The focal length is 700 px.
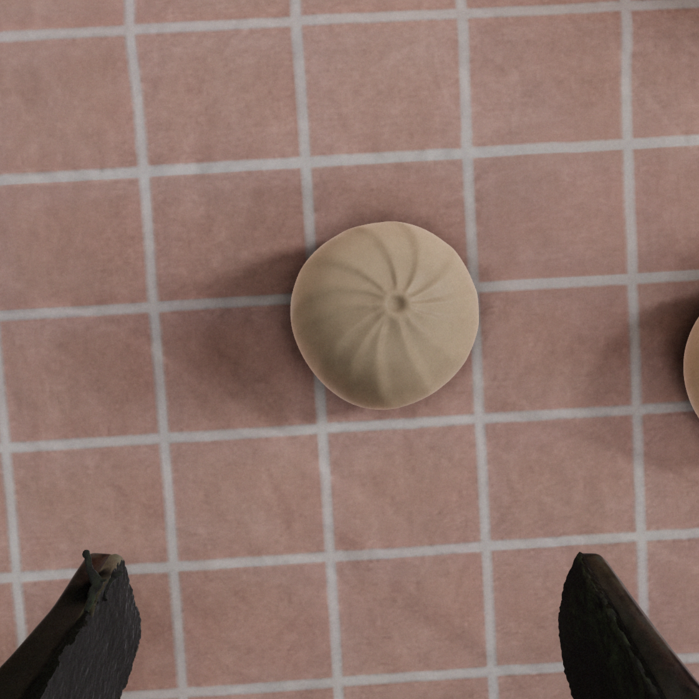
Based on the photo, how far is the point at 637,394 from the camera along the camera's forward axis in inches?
8.28

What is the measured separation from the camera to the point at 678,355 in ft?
0.688

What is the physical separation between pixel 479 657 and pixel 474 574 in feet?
0.086

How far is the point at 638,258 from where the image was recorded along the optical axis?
20.9 centimetres

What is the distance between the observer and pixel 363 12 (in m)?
0.203

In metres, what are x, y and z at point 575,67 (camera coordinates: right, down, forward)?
(0.066, -0.082, 0.206)

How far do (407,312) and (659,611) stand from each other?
12.8 centimetres

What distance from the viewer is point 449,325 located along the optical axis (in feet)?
0.574

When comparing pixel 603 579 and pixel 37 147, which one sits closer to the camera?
pixel 603 579

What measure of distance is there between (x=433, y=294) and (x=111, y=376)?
3.98 inches

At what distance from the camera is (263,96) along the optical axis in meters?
0.205

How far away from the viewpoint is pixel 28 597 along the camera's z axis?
0.693 ft

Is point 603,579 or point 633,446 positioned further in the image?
point 633,446

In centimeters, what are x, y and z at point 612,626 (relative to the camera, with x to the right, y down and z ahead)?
(4.1, 4.4, 10.9)

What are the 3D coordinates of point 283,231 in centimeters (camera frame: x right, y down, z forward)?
(-2.0, -3.5, 20.8)

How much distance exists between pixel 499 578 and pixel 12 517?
0.149 m

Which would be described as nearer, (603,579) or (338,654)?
(603,579)

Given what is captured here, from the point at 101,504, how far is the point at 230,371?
0.184 feet

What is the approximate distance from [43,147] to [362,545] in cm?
15.1

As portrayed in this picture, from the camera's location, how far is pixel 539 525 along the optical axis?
0.695 feet

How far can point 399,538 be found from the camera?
0.692 ft
